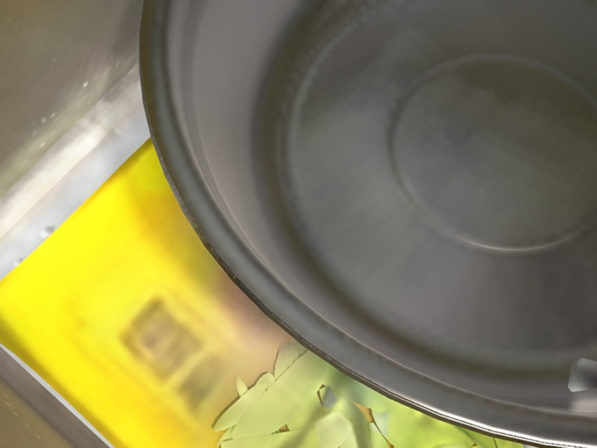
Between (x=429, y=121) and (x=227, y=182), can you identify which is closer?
(x=227, y=182)

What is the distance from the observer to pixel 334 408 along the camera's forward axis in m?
0.258

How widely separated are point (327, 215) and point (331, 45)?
72mm

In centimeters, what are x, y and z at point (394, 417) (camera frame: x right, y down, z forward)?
(3.1, 6.3, 25.8)

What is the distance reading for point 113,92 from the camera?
28.9 cm

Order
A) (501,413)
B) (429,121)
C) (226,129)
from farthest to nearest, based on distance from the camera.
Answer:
(429,121) → (226,129) → (501,413)

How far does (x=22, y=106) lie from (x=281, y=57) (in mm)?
98

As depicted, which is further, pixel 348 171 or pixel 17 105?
pixel 348 171

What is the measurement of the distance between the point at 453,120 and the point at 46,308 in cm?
15.8

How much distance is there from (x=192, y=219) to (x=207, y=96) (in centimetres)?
6.8

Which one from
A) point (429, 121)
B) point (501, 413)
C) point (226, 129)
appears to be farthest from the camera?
point (429, 121)

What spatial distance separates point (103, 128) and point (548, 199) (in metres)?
0.161

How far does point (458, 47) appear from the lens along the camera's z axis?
304 millimetres

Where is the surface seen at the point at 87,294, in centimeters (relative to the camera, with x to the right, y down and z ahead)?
(-7.2, 2.4, 26.8)

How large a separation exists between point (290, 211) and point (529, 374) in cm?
9.4

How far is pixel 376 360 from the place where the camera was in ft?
0.592

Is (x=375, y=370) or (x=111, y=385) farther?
(x=111, y=385)

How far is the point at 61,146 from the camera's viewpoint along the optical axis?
0.927 ft

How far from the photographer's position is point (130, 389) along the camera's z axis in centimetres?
25.9

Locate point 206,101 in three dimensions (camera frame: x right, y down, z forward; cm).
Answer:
(-2.9, -3.8, 24.9)

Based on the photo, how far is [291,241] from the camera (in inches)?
10.56

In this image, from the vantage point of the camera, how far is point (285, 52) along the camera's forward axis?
0.299 m

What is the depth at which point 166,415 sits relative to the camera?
0.257 m
